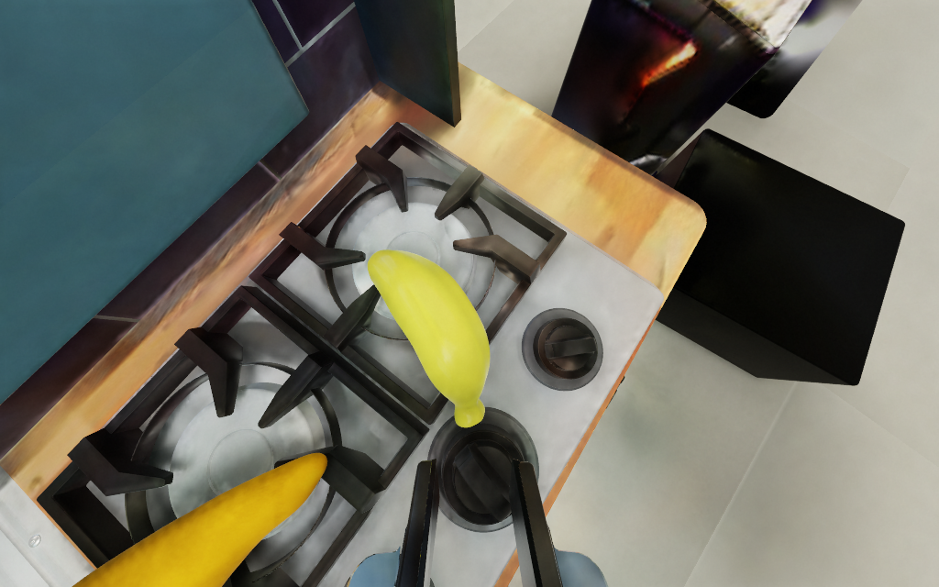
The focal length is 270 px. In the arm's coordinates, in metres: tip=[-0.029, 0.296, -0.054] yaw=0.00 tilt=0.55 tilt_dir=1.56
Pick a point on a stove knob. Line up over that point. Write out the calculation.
Stove knob: at (571, 344)
Where the gripper would land: (473, 454)
Offset right in the picture ≈ 0.051 m
Offset up in the picture ≈ 0.052 m
Picture right, in the arm's axes = (cos(yaw), sin(yaw)) = (cos(0.00), sin(0.00)) = (1.000, 0.000)
Picture up, in the arm's axes = (-sin(yaw), cos(yaw)) = (0.000, 1.000)
Move = offset right × picture right + offset up × picture up = 0.051 × (1.000, 0.000) + 0.052 × (0.000, 1.000) = (0.051, 0.052) m
Target = tip + move = (-0.029, 0.296) + (0.051, 0.052) = (0.022, 0.348) m
Length of the move = √(0.051² + 0.052²) = 0.073 m
Lined up before moving (within 0.02 m)? 0.073 ≥ 0.02, so no
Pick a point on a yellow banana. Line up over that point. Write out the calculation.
Yellow banana: at (458, 345)
Where the gripper would land: (473, 454)
Offset right in the picture ≈ -0.006 m
Offset up in the picture ≈ 0.051 m
Picture right, in the arm's axes = (cos(yaw), sin(yaw)) = (cos(0.00), sin(0.00)) = (1.000, 0.000)
Picture up, in the arm's axes = (-sin(yaw), cos(yaw)) = (0.000, 1.000)
Move = offset right × picture right + offset up × picture up = -0.006 × (1.000, 0.000) + 0.051 × (0.000, 1.000) = (-0.006, 0.051) m
Target = tip + move = (-0.029, 0.296) + (-0.006, 0.051) = (-0.035, 0.347) m
Length of the move = √((-0.006)² + 0.051²) = 0.051 m
Lined up before moving (within 0.02 m)? 0.051 ≥ 0.02, so no
